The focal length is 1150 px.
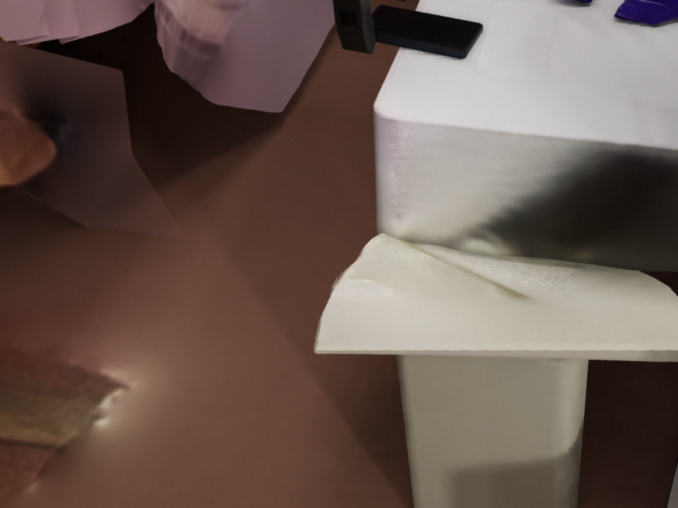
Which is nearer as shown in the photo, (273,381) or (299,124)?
(273,381)

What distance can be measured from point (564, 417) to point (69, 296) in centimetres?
118.1

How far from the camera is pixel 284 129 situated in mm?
2639

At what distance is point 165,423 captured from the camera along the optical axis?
2109mm

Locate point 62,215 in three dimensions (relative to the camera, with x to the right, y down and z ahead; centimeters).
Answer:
(-60.4, -8.3, 252.1)

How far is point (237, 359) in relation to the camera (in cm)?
219.3

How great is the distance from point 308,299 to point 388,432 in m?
0.36

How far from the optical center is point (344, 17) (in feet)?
4.95

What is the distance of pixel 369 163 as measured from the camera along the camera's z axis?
2528mm

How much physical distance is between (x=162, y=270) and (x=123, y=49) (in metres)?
0.80

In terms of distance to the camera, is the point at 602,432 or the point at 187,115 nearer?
the point at 602,432

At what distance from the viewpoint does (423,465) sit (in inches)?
69.38

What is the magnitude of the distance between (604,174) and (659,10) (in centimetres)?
26.4

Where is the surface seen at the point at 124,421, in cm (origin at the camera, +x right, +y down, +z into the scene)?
(-39.5, 30.8, 212.3)

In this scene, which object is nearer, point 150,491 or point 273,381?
point 150,491

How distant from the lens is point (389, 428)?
6.718ft

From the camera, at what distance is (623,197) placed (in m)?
1.44
